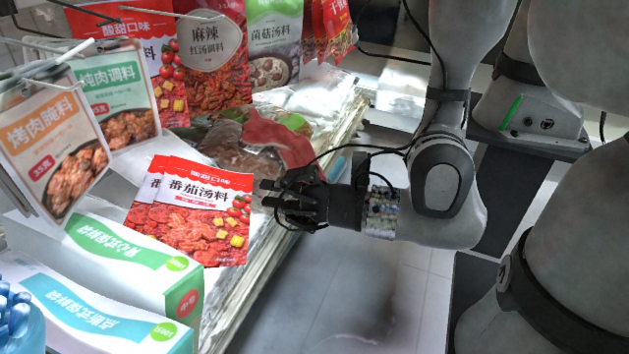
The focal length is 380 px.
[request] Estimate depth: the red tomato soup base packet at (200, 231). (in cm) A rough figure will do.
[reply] 55
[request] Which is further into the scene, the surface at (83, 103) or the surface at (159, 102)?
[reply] surface at (159, 102)
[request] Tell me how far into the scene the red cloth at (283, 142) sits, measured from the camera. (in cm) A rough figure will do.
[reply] 77
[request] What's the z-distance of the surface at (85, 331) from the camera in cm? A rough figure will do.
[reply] 38
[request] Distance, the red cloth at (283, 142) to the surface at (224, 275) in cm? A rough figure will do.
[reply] 31
